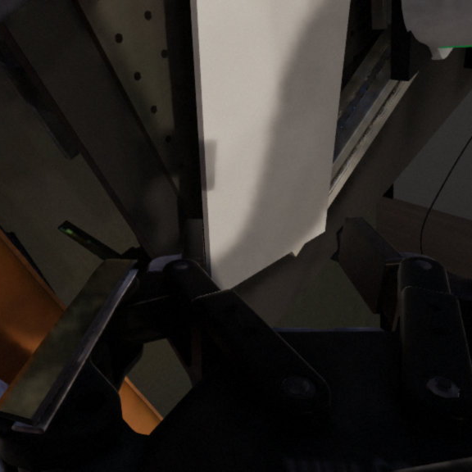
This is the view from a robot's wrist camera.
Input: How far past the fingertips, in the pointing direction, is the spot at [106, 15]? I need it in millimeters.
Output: About 112 millimeters
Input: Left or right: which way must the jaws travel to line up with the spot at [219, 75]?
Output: Left
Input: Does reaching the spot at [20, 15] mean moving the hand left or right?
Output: Left
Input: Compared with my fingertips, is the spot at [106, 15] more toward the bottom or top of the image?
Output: Top
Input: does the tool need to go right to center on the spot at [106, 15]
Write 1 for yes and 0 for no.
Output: 0
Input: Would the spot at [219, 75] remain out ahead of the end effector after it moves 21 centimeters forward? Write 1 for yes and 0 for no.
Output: 0
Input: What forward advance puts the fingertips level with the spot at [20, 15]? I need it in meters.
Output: About 0.086 meters
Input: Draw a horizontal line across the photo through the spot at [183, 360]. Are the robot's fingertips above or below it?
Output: Above
